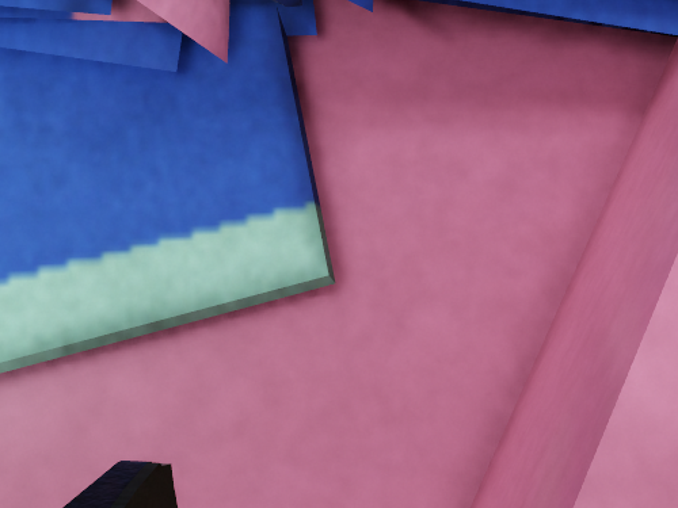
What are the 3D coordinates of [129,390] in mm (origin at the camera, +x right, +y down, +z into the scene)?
(-34, 22, 228)

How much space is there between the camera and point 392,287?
0.782ft

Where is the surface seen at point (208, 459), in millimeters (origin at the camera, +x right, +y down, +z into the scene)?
(-21, 33, 227)

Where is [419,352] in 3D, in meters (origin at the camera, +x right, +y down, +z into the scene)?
(0.014, 0.017, 0.236)

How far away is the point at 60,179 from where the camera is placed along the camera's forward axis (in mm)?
232

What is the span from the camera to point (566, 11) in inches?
9.11

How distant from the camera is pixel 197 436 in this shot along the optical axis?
227mm

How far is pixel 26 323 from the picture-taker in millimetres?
225

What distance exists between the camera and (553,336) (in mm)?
230

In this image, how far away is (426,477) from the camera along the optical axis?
0.754 feet

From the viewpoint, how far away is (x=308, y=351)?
23.4cm

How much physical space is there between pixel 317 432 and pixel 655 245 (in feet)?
0.241

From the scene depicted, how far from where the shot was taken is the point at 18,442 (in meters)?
0.224
